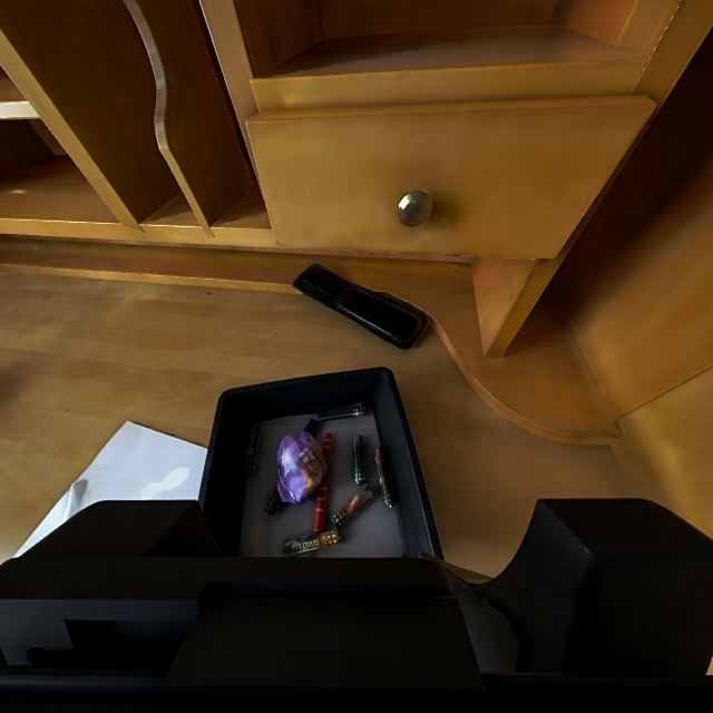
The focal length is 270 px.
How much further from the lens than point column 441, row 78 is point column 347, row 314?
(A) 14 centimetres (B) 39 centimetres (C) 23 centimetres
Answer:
C
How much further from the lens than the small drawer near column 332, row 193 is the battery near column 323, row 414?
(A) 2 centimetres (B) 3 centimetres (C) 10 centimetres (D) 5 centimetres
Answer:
C
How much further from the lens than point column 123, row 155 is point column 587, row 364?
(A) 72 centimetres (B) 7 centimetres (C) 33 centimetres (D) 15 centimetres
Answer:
B
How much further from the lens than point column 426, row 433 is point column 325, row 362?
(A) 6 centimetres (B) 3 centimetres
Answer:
A
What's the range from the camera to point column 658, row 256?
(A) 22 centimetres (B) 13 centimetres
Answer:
A
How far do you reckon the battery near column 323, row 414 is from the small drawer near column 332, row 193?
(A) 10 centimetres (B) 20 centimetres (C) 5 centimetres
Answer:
B
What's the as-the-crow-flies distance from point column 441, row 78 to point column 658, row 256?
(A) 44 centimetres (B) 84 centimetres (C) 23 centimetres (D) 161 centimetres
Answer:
C
